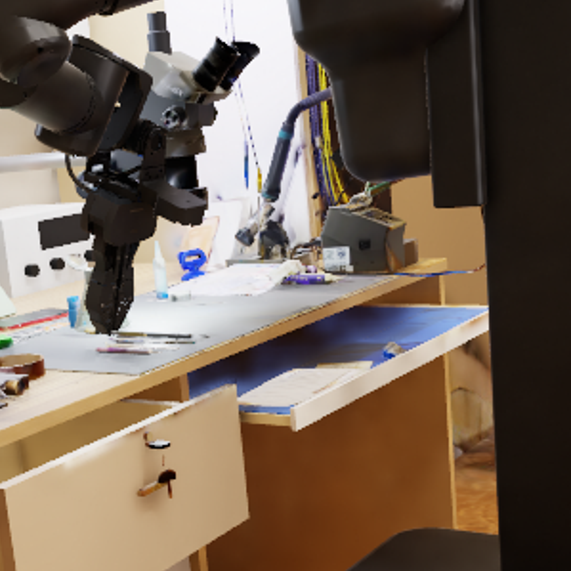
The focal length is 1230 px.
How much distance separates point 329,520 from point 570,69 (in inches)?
50.24

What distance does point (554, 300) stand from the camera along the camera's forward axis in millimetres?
1393

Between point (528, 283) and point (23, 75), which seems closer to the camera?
point (23, 75)

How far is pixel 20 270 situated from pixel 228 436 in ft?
2.764

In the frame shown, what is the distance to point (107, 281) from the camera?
152.9cm

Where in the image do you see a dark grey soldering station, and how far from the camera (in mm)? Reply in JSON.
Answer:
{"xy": [375, 245], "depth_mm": 2065}

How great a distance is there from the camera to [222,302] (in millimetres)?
1927

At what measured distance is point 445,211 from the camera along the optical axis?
10.690 feet

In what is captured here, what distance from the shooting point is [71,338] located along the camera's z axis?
5.682 ft

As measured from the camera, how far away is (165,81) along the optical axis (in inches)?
68.94

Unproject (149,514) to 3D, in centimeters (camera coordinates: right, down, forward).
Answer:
(-15.4, 26.1, 137.4)

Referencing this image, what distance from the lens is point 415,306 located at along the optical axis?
218.4 centimetres

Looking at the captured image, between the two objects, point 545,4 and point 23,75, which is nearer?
point 23,75

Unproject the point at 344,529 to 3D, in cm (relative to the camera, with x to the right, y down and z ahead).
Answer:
(11.7, 47.8, 238.4)

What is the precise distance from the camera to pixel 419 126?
1427 millimetres

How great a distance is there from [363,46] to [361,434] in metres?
1.059

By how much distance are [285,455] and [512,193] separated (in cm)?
114.5
